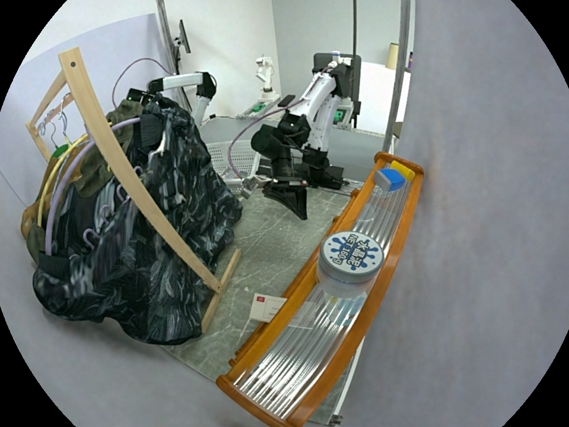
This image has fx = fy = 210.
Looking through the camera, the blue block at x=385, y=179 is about 33 cm away.
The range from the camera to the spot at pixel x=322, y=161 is 68 cm.
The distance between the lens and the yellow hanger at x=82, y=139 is 25 cm.
